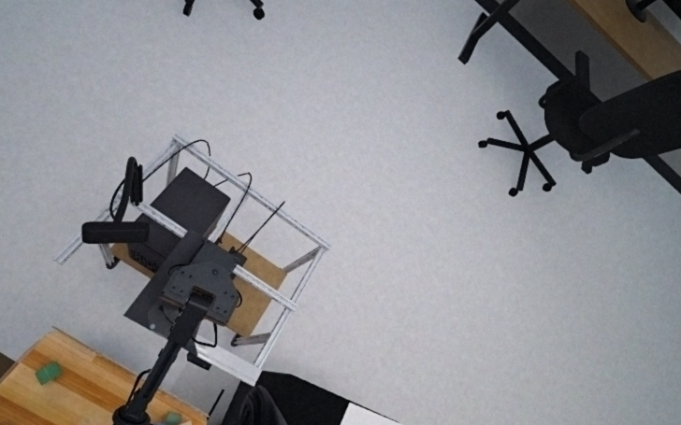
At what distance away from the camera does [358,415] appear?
106.2cm

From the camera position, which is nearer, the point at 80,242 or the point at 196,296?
the point at 196,296

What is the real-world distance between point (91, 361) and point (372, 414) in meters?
0.732

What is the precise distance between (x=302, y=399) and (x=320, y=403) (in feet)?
0.177

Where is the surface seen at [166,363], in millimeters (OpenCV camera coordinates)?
(-243, 212, 524)

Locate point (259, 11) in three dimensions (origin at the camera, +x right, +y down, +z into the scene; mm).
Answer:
(-424, -1048, 1957)

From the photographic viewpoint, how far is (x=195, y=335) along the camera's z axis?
2.865 ft

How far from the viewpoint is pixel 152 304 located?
858 mm

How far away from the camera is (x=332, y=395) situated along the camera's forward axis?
105.1 cm

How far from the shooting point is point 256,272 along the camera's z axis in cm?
138.9

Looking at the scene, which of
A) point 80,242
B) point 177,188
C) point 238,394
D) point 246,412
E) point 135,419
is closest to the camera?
point 135,419

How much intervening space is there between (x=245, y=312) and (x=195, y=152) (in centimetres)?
59.9

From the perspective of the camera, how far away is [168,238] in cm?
100.7

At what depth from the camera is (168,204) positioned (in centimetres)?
103.6

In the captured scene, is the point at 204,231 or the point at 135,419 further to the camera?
the point at 204,231

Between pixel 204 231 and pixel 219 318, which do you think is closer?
pixel 219 318

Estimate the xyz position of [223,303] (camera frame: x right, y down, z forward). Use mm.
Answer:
(-171, 132, 546)

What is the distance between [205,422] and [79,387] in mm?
272

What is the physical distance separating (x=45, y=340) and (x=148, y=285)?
215 millimetres

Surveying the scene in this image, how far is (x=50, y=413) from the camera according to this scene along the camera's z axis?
0.742 meters

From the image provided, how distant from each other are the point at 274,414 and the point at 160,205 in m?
0.617

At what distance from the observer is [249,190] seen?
106.7cm

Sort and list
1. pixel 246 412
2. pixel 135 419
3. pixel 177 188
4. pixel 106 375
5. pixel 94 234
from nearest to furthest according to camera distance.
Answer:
1. pixel 135 419
2. pixel 94 234
3. pixel 106 375
4. pixel 246 412
5. pixel 177 188
